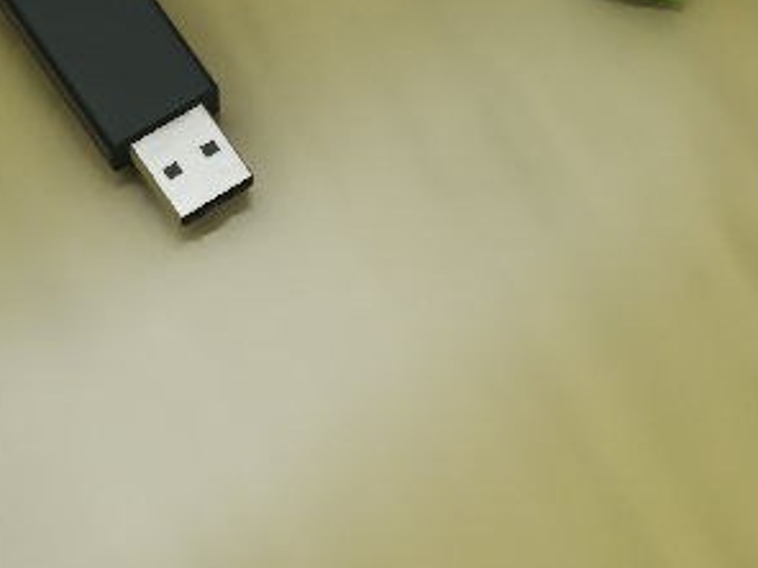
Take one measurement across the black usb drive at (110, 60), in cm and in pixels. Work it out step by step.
Physical size ~ 1.8 cm
Opposite edges: (61, 95), (171, 19)
Size in the image = sqrt((171 - 61)**2 + (95 - 19)**2) = 134 px
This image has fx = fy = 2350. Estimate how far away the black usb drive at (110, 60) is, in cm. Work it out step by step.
Distance = focal length * physical size / size in the image = 2350 * 1.8 / 134 = 31.6 cm
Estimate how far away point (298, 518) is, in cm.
31.6
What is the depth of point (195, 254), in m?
0.33
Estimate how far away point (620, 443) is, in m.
0.33
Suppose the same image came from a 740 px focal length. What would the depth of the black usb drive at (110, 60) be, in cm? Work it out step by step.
Distance = focal length * physical size / size in the image = 740 * 1.8 / 134 = 9.9 cm
